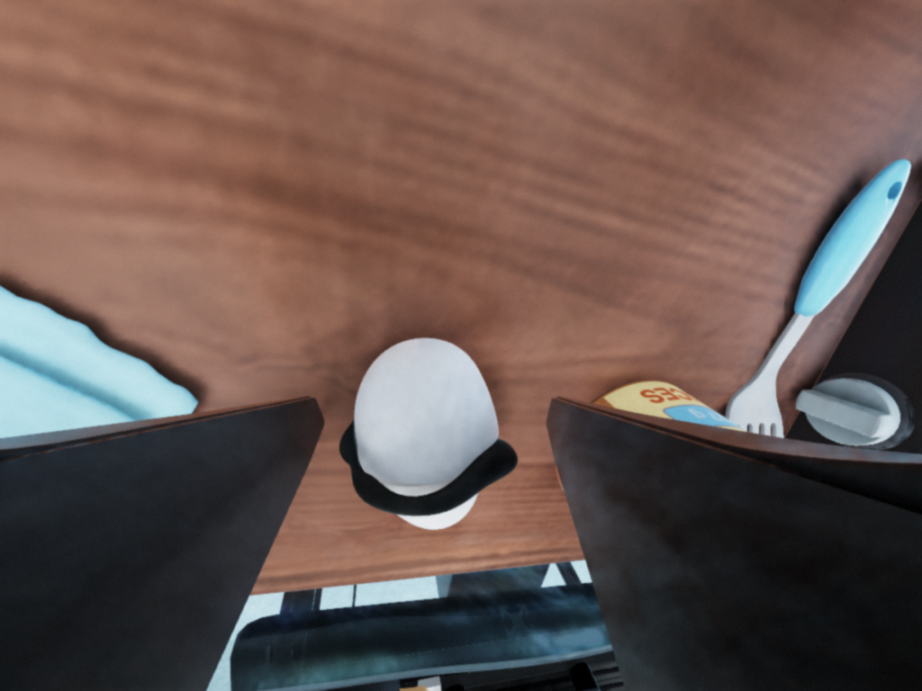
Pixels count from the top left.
**How far forward is the spatula, measured from the fingertips along where the gripper points? Reply in plain English.**
Only counting the approach direction, the spatula is forward of the fingertip plane by 45 millimetres.

**find the forward offset of point [361, 211] from the fingertips along the tool axis
Reply in plain English.**
Along the tool axis, point [361, 211] sits beyond the tool tip by 24 millimetres.

**What's the remaining forward stroke to point [6, 228]? Reply in plain English.**
The approach depth from the fingertips to point [6, 228] is about 7 millimetres.

